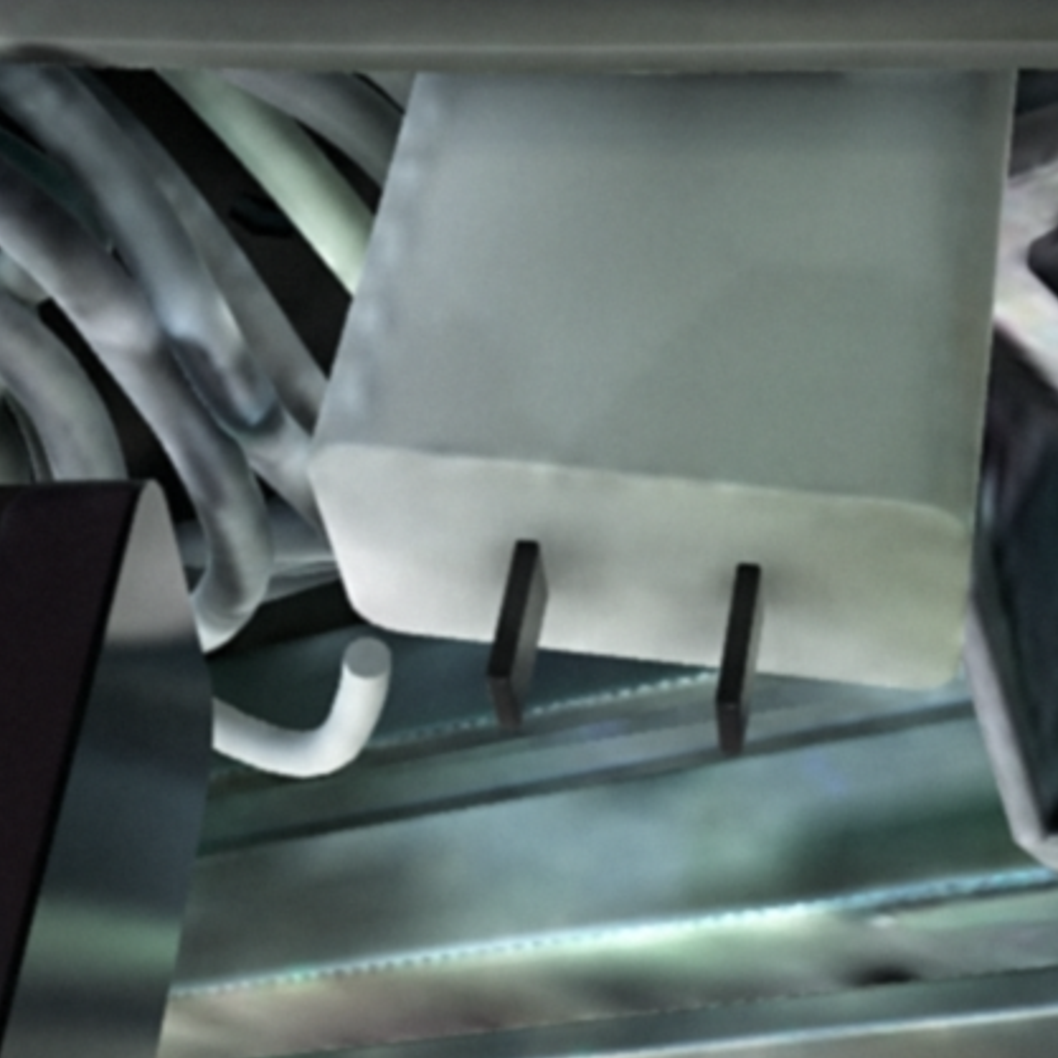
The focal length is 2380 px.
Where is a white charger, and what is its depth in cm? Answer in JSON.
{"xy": [605, 424], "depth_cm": 12.9}
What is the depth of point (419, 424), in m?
0.130
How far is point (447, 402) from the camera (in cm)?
13.0
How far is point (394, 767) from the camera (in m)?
0.244
